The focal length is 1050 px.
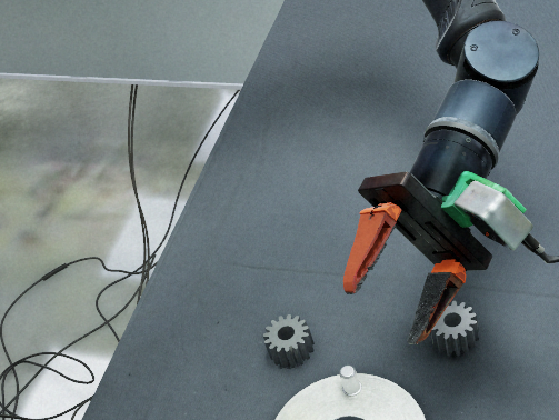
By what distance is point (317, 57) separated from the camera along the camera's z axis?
1245 millimetres

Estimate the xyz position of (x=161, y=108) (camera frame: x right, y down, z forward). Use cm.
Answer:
(-30.0, -25.9, 269.6)

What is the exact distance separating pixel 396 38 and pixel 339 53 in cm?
6.9

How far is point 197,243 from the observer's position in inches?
42.48

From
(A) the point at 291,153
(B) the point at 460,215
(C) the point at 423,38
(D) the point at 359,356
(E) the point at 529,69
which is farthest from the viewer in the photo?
(C) the point at 423,38

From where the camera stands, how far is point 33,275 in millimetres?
2386

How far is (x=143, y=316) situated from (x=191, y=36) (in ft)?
3.40

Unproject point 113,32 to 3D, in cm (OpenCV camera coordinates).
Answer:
(-31.7, -34.0, 203.2)

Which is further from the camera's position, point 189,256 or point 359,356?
point 189,256

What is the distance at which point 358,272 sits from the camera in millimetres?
759

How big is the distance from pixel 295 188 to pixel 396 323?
21.5 cm

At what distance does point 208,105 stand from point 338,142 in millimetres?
1559

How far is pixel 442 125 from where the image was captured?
2.678 ft

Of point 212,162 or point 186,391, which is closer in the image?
point 186,391

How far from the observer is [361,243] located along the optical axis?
76.6 centimetres

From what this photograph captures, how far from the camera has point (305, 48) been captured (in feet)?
4.14

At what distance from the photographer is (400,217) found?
80.0cm
